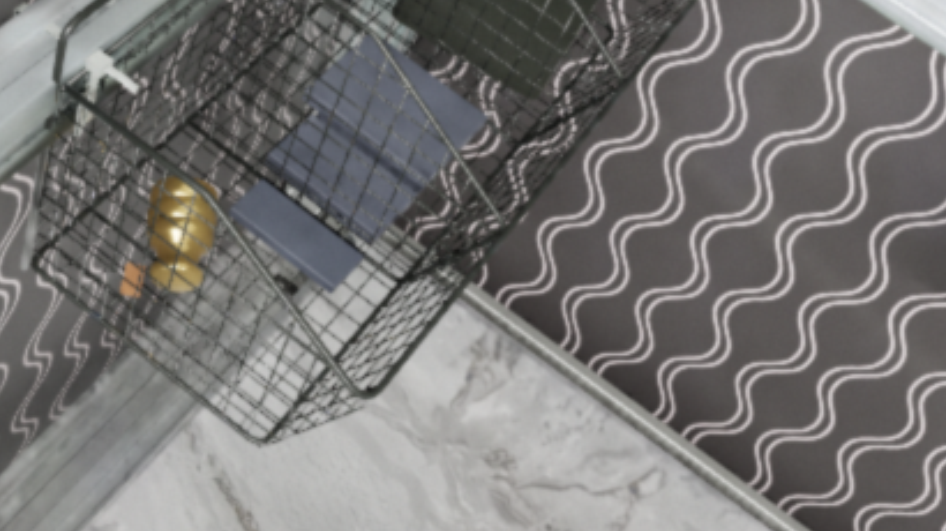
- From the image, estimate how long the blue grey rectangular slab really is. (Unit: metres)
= 0.057
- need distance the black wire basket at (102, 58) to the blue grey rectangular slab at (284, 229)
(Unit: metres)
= 0.147
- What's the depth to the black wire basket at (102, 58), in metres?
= 0.494
